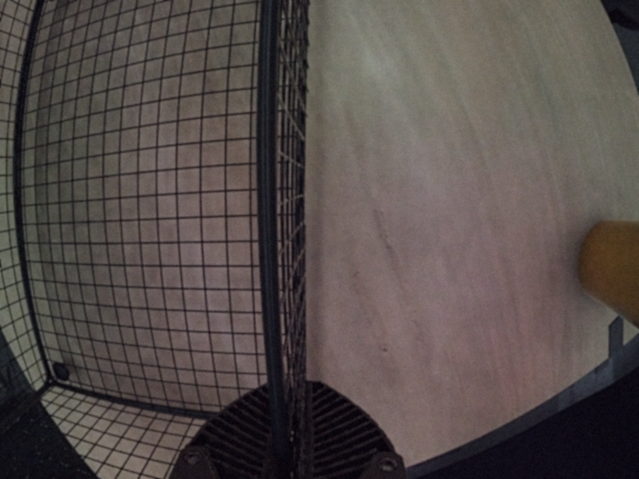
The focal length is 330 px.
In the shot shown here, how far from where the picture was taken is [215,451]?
0.076 metres

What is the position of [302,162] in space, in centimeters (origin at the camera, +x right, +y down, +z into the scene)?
(-0.8, -3.5, 14.7)

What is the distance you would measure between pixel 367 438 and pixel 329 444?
0.46 inches

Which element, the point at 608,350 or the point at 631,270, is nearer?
the point at 631,270

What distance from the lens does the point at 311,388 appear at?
110 mm

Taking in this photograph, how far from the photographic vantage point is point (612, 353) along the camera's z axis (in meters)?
0.199

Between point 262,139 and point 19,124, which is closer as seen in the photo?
point 262,139

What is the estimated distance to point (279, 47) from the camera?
0.223ft

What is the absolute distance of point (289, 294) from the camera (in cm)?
10.5

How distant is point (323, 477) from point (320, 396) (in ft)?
0.131

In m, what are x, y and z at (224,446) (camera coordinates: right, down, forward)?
(-0.027, 0.060, 0.079)

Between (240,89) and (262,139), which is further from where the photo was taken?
(240,89)

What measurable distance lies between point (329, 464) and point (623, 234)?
0.211m

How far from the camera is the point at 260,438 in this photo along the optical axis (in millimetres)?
85

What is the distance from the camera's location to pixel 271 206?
65 mm

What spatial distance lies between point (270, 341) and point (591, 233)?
231 mm

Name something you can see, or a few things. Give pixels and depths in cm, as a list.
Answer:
- black wire basket [274,377]: 7.2 cm

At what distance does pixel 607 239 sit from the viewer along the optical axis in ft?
0.517
